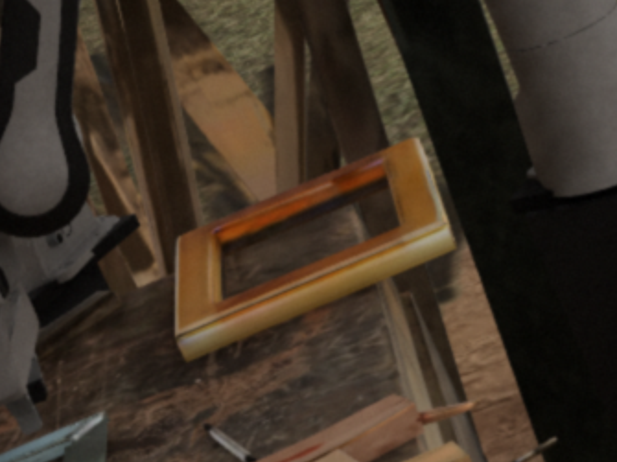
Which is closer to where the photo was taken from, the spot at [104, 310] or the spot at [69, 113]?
the spot at [69, 113]

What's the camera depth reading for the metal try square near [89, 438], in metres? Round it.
2.5 m

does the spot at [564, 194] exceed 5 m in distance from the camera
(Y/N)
N

